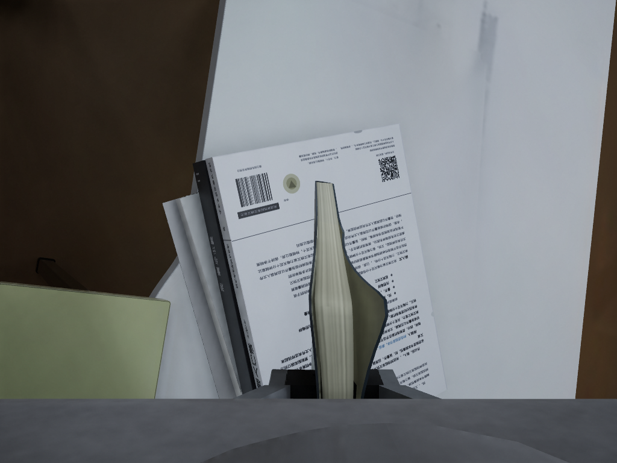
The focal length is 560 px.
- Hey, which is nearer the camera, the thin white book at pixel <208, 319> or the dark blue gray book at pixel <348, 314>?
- The dark blue gray book
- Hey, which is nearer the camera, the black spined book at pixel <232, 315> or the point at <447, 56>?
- The black spined book at pixel <232, 315>
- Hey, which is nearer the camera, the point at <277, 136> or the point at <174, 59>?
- The point at <277, 136>
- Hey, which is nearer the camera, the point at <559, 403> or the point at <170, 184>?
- The point at <559, 403>
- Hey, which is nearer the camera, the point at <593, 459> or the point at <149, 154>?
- The point at <593, 459>
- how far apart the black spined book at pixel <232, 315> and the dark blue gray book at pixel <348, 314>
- Roughly 30.3cm
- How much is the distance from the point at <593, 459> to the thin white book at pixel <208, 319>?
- Roughly 38.9cm
